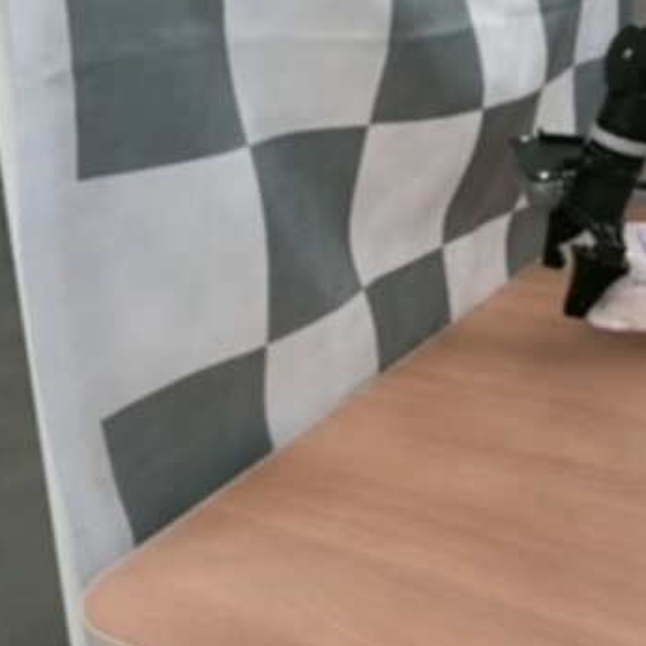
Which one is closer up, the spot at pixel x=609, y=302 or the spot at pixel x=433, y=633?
The spot at pixel x=433, y=633, it seems.

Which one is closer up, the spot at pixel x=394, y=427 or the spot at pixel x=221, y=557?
The spot at pixel x=221, y=557, it seems.

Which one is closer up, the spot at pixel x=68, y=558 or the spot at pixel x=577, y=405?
The spot at pixel x=68, y=558, it seems.

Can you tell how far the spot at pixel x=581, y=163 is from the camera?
It's about 81.9 centimeters away.

